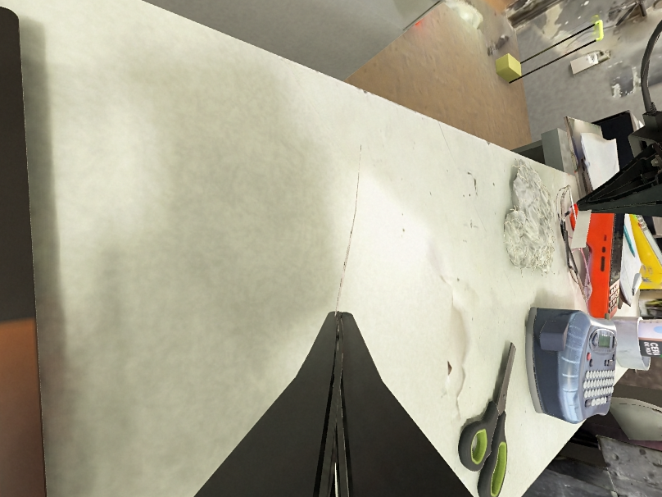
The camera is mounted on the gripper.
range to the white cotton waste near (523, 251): 36.7 centimeters
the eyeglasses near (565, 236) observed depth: 46.8 centimeters
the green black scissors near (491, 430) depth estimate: 29.1 centimeters
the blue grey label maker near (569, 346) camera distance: 33.7 centimeters
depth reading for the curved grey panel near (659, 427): 55.4 centimeters
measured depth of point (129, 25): 15.8 centimeters
